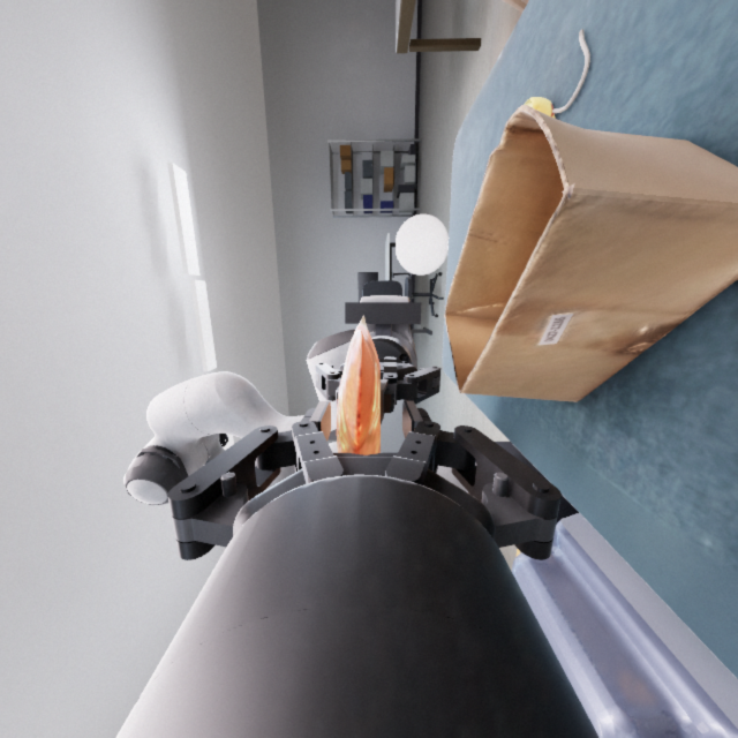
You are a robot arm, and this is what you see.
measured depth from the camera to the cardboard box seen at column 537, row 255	19.0cm
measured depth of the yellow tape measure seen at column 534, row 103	39.0cm
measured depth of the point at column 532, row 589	41.1cm
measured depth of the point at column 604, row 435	31.1cm
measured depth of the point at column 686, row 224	16.8cm
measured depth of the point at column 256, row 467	14.8cm
